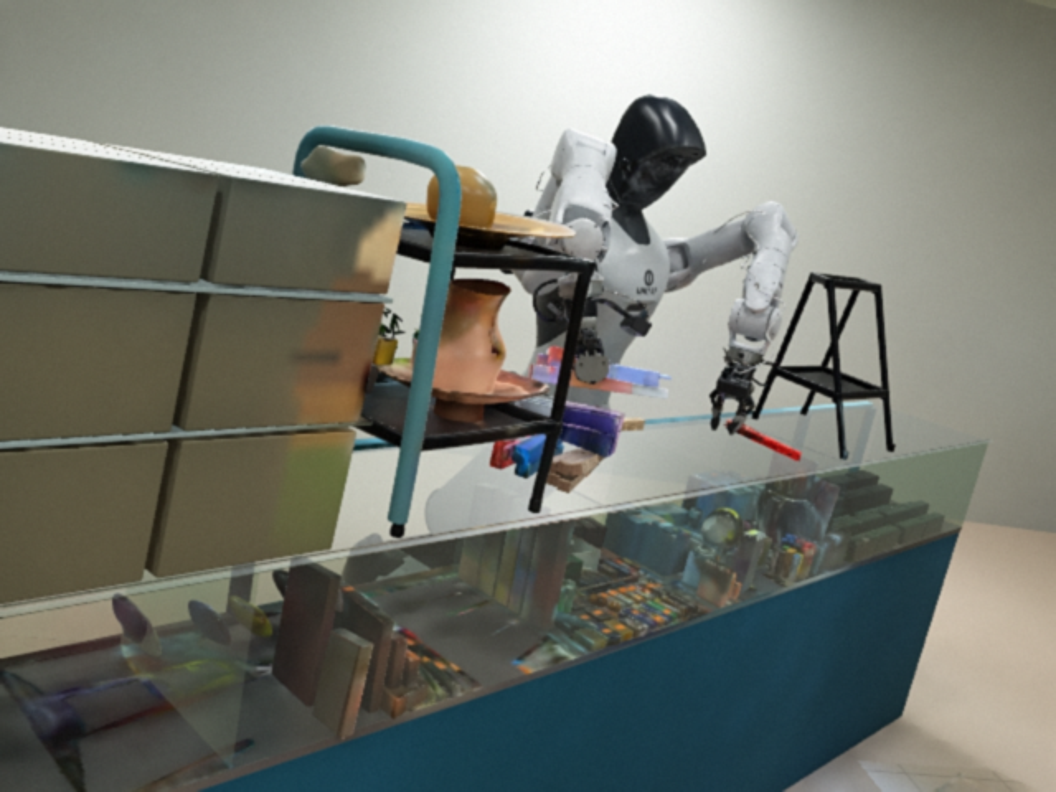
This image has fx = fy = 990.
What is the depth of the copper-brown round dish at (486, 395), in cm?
153.4
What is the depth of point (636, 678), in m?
1.86
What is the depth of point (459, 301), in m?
1.45
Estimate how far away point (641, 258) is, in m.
2.26
